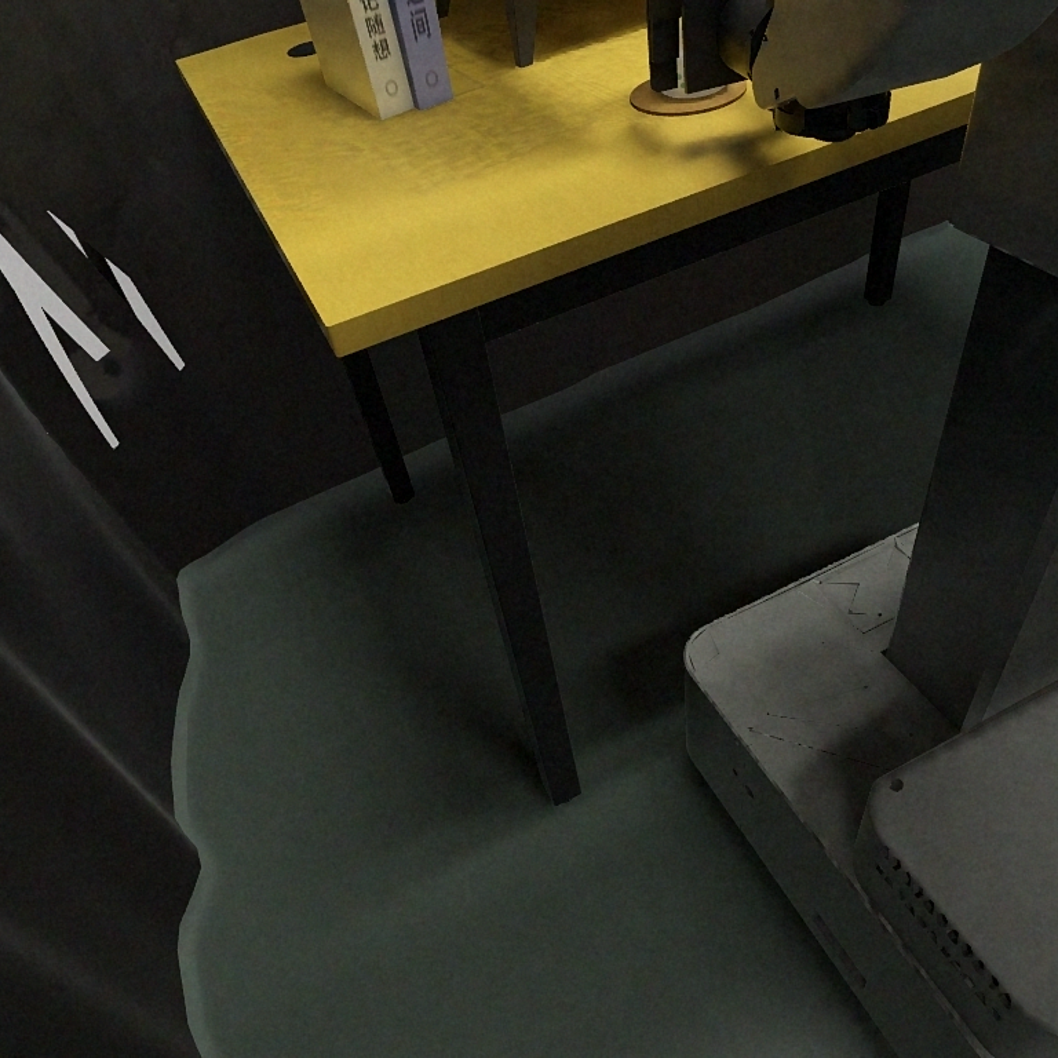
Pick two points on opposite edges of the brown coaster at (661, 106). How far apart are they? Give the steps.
Real size ≈ 9.7 cm
Edge pixels: (629, 97), (739, 98)
Apparent size = √((739 − 629)² + (98 − 97)²) = 110 px
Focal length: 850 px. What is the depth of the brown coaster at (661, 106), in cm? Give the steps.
Depth = focal length × real size ÷ apparent size = 850 × 9.7 ÷ 110 = 75.0 cm
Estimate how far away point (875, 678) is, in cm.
89.5
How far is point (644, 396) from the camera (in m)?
1.684
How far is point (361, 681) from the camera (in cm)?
129.8
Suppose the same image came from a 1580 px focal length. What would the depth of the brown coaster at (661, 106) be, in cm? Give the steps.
Depth = focal length × real size ÷ apparent size = 1580 × 9.7 ÷ 110 = 139.3 cm
